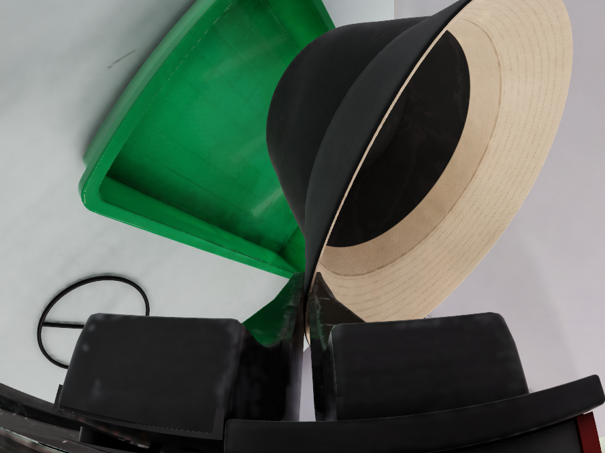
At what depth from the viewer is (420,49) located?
0.079 meters

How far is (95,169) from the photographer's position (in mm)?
193

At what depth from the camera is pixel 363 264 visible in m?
0.246

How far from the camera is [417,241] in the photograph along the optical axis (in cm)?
27.1

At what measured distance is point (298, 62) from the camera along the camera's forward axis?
0.598ft

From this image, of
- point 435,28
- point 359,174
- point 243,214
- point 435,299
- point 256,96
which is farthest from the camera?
point 243,214

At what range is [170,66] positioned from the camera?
0.196 m

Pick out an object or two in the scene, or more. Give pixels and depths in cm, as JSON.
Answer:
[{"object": "bucket hat", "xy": [452, 130], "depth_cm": 26.0}, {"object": "black wire hat stand", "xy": [69, 289], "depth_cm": 27.5}]

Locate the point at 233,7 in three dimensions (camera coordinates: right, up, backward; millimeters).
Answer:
(-62, 200, -261)

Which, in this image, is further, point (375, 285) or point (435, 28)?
point (375, 285)

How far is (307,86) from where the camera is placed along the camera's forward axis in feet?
0.528

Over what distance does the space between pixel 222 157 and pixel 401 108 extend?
7.49 inches

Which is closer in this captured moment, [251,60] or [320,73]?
[320,73]

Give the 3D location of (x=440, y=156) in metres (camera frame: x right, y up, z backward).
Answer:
(0.120, 0.062, -0.274)

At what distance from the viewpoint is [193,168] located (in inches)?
12.98

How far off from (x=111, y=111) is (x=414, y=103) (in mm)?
254

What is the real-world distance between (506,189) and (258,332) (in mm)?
266

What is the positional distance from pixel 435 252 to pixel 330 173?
194 millimetres
